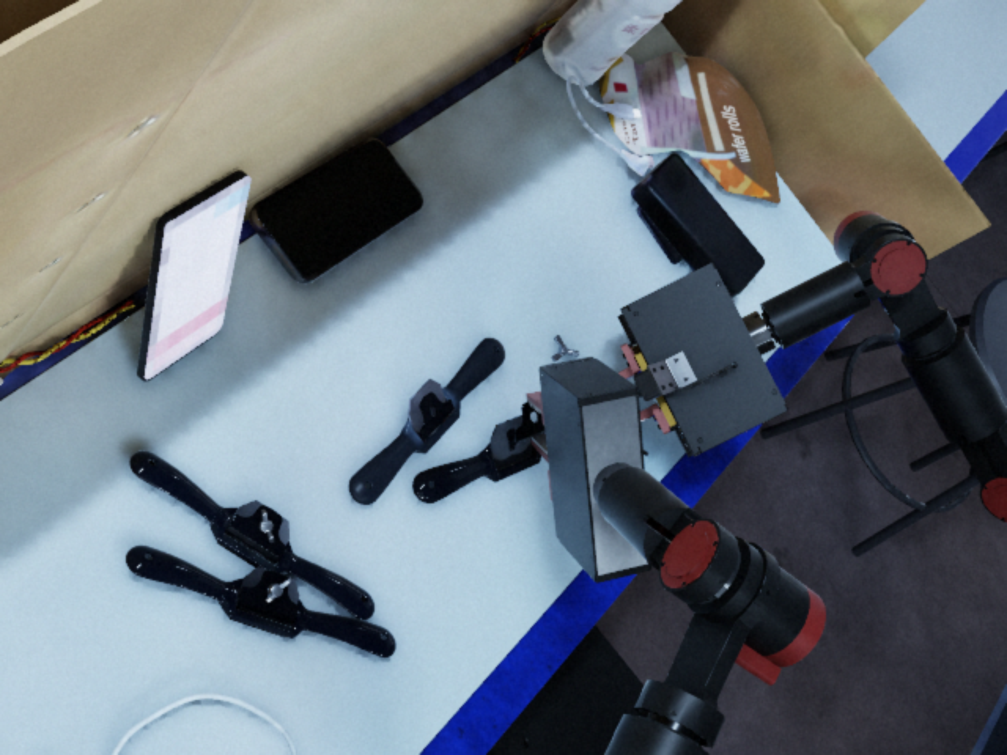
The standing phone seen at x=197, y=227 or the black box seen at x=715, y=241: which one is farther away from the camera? black box
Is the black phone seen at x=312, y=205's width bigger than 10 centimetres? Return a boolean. false
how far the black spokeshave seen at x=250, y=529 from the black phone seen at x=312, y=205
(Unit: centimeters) 28.2
